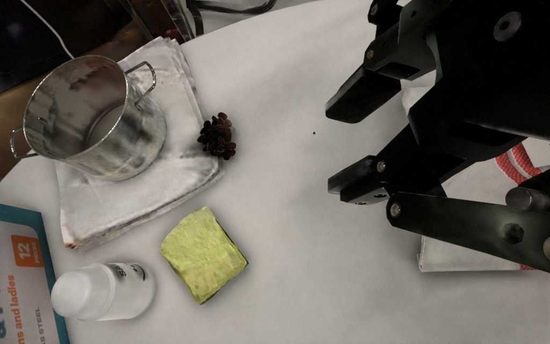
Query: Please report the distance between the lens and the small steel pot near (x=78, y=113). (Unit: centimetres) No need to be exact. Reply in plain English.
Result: The depth is 31 cm.
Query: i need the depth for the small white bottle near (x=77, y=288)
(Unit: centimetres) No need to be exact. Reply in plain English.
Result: About 21 cm from the camera.
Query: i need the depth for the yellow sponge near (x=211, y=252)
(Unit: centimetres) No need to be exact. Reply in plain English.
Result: Maybe 25 cm.
